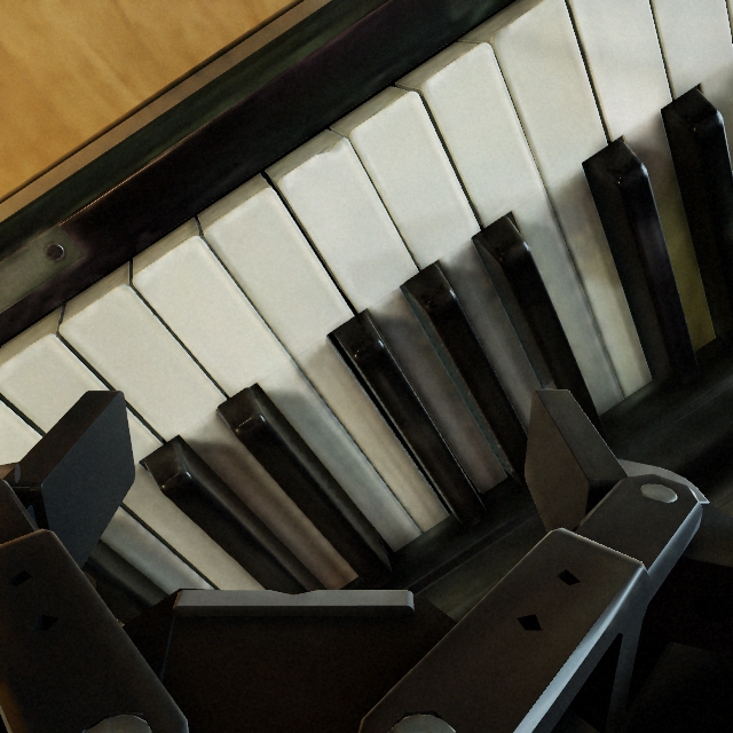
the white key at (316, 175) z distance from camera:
18.1 cm
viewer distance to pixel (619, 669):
7.7 cm
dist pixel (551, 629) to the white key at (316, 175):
14.3 cm
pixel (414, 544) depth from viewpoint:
25.5 cm
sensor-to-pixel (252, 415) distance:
20.0 cm
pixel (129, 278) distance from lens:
18.5 cm
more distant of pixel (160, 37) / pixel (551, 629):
Pixel (160, 37)
